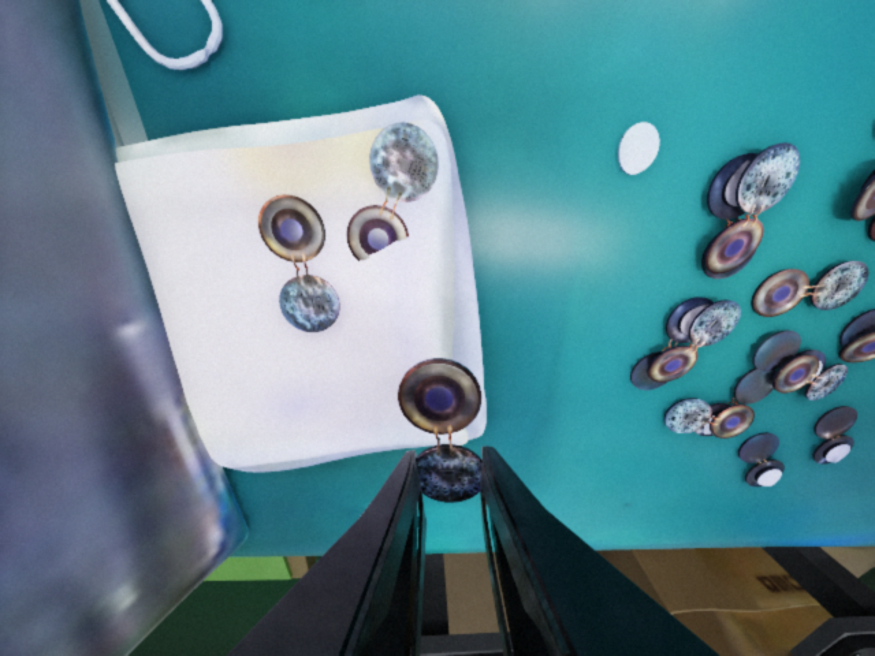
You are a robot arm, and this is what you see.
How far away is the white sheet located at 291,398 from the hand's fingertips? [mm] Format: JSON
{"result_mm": 88}
